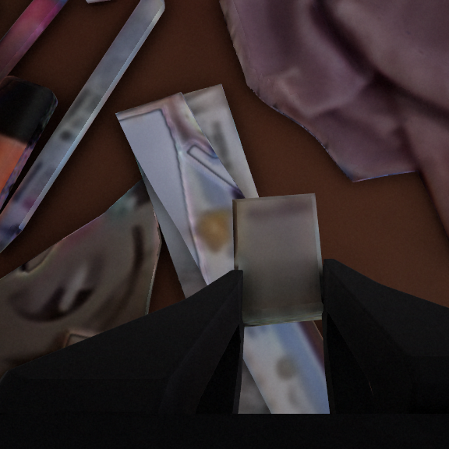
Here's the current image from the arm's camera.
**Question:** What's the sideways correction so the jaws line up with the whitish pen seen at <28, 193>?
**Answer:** Just about 0.105m to the left.

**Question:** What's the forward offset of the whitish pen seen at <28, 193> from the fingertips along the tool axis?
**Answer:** 0.101m ahead.

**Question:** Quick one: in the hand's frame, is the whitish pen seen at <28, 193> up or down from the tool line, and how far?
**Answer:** Move the gripper 0.018m down.

